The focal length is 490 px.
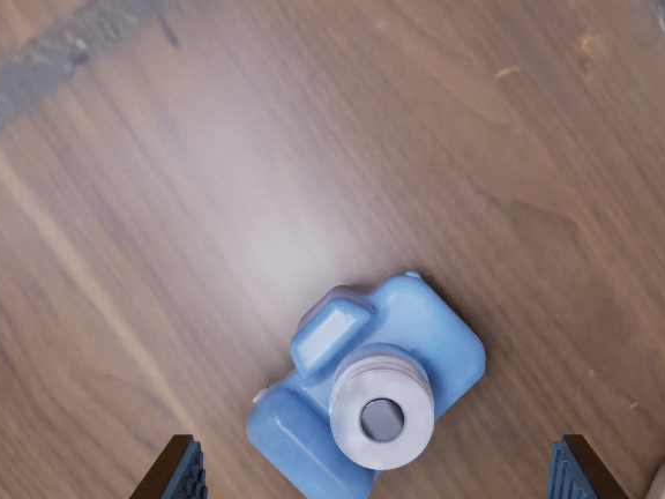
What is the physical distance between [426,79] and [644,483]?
18.6 cm

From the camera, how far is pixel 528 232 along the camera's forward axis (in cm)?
18.5

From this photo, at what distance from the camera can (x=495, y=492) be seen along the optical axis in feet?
0.639

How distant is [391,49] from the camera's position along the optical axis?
18.3 cm

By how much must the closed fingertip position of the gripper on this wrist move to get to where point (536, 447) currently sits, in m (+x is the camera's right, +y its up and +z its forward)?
(0.071, -0.028, 0.056)

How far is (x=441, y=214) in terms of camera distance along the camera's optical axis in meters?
0.187

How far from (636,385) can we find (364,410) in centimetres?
11.9

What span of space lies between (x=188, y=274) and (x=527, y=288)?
13.4 cm

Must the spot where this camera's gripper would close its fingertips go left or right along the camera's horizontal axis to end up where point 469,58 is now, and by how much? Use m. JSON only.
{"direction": "right", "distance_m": 0.039}

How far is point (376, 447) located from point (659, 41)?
181 millimetres

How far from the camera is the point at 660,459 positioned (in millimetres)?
189

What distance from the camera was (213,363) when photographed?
0.198 metres

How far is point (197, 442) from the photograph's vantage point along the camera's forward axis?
121mm

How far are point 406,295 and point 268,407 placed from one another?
2.41 inches

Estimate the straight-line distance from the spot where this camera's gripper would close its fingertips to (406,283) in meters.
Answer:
0.056

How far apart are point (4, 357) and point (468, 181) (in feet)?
0.644

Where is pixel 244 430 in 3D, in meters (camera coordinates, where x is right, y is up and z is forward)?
(-0.035, -0.073, 0.200)

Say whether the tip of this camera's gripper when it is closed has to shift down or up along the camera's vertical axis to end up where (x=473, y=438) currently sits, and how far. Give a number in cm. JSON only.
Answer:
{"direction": "down", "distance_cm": 2.4}

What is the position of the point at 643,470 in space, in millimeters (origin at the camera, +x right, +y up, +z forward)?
(128, -91, 190)

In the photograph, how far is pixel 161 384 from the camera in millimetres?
201

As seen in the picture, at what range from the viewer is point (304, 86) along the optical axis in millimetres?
186

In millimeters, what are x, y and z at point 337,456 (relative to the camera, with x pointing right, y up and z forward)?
(2, -71, 168)

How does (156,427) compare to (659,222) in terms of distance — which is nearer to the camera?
(659,222)

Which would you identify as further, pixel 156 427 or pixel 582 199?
pixel 156 427
